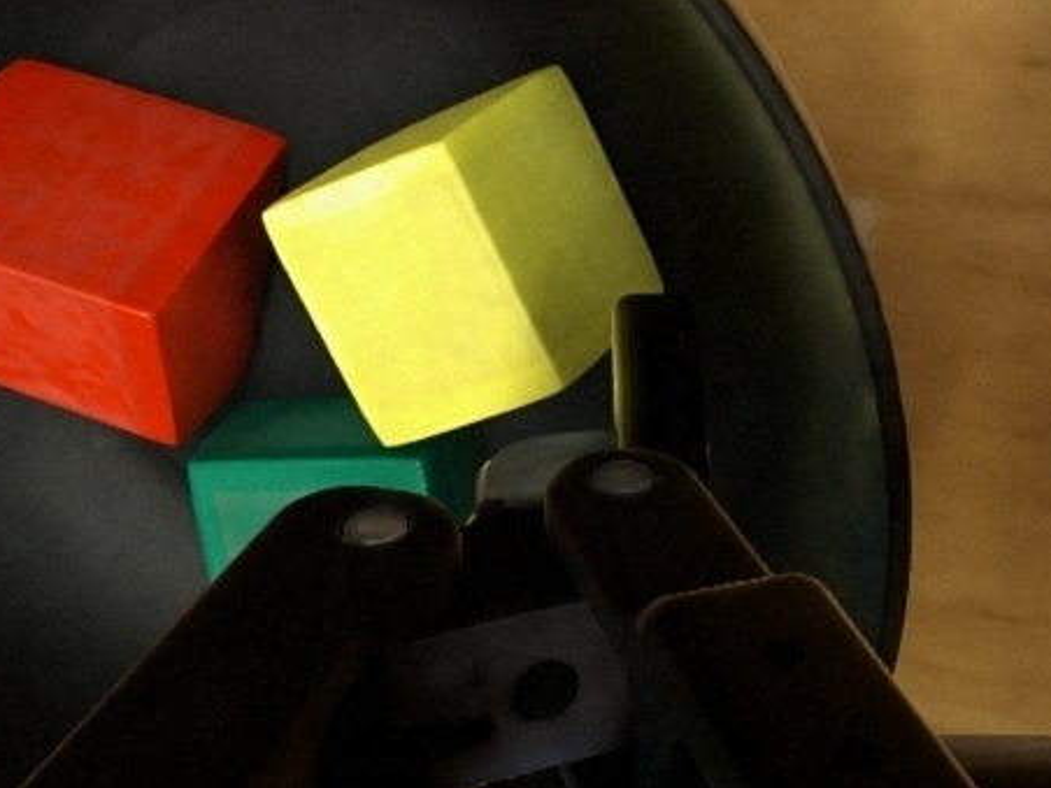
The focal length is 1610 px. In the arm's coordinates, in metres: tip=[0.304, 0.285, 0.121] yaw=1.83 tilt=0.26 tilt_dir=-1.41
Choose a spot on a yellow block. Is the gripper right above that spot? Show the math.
Yellow block: pixel (480, 282)
Going straight down, the gripper lands at: (911, 230)
Offset right in the picture ≈ -0.048 m
Offset up in the picture ≈ 0.001 m
Picture right, in the arm's axes = (cos(yaw), sin(yaw)) = (cos(1.83), sin(1.83)) = (-0.256, 0.967)
Picture up, in the arm's axes = (-sin(yaw), cos(yaw)) = (-0.967, -0.256)
Move = offset right × picture right + offset up × picture up = -0.048 × (-0.256, 0.967) + 0.001 × (-0.967, -0.256) = (0.011, -0.047) m
Goal = tip + move = (0.304, 0.285) + (0.011, -0.047) = (0.315, 0.238) m
Distance to move = √(0.011² + (-0.047)²) = 0.048 m
Lined up (within 0.02 m)? 0.048 ≥ 0.02, so no
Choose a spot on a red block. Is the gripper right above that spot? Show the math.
Red block: pixel (40, 284)
Going straight down, the gripper lands at: (911, 230)
Offset right in the picture ≈ -0.099 m
Offset up in the picture ≈ 0.000 m
Picture right, in the arm's axes = (cos(yaw), sin(yaw)) = (cos(1.83), sin(1.83)) = (-0.256, 0.967)
Picture up, in the arm's axes = (-sin(yaw), cos(yaw)) = (-0.967, -0.256)
Move = offset right × picture right + offset up × picture up = -0.099 × (-0.256, 0.967) + 0.000 × (-0.967, -0.256) = (0.025, -0.096) m
Goal = tip + move = (0.304, 0.285) + (0.025, -0.096) = (0.329, 0.189) m
Distance to move = √(0.025² + (-0.096)²) = 0.099 m
Lined up (within 0.02 m)? 0.099 ≥ 0.02, so no
